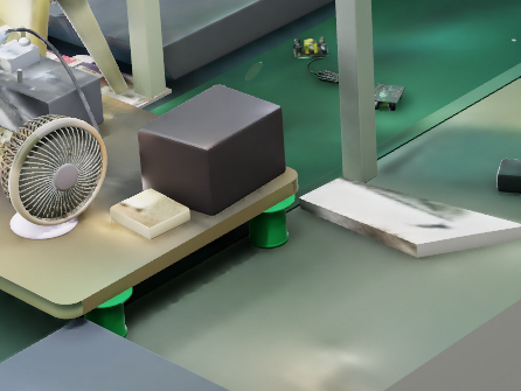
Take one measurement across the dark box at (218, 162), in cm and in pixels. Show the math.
Real span ≈ 15.3 cm
Opposite edges: (184, 101), (240, 199)
Apparent span = √((240 − 184)² + (199 − 101)²) = 113 px
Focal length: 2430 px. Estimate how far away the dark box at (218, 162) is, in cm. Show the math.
Distance from the camera = focal length × real span ÷ apparent span = 2430 × 15.3 ÷ 113 = 329.0 cm
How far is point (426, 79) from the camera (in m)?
3.623
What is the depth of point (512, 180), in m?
3.283
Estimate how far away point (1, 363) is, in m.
2.913
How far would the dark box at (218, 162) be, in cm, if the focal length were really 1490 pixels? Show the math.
Distance from the camera = focal length × real span ÷ apparent span = 1490 × 15.3 ÷ 113 = 201.7 cm
